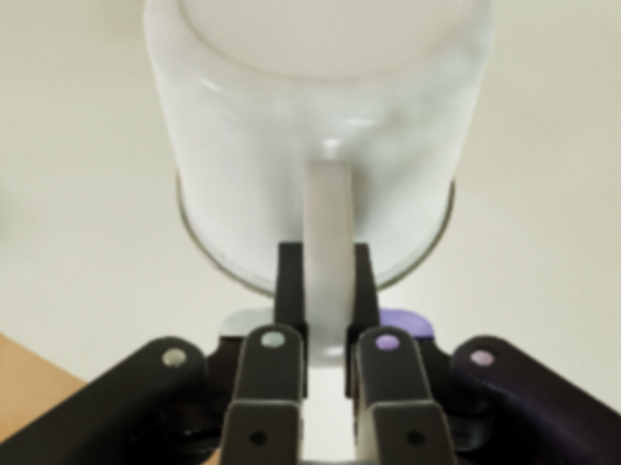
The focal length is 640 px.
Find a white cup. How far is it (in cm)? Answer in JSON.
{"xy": [320, 36], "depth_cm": 13.7}
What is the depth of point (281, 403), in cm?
10.3
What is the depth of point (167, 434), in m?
0.122
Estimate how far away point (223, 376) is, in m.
0.122
